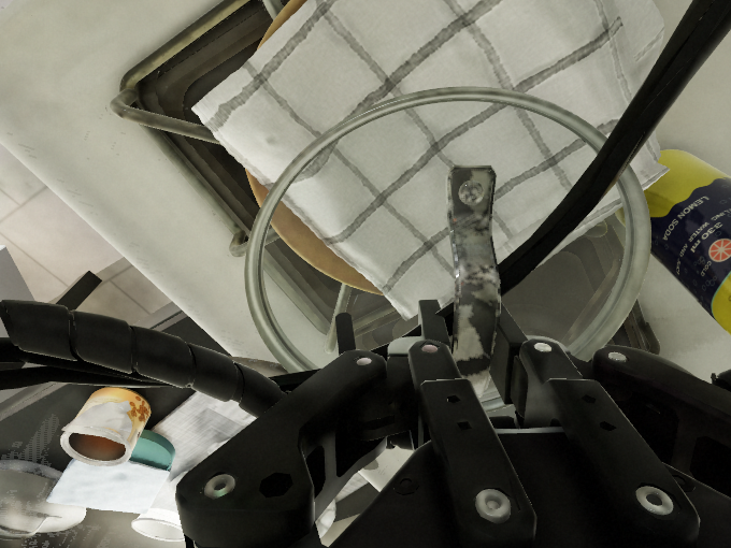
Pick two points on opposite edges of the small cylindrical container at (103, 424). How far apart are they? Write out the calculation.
True size ≈ 8.0 cm
Endpoints: (78, 413), (137, 440)
Size in pixels = √((137 − 78)² + (440 − 413)²) = 65 px
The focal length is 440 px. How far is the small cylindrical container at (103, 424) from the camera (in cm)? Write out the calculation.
Distance from the camera = focal length × true size ÷ size in pixels = 440 × 8.0 ÷ 65 = 54.2 cm
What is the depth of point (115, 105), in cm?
21.9
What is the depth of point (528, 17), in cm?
17.7
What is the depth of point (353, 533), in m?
0.072
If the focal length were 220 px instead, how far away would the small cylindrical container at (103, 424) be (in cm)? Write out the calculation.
Distance from the camera = focal length × true size ÷ size in pixels = 220 × 8.0 ÷ 65 = 27.1 cm
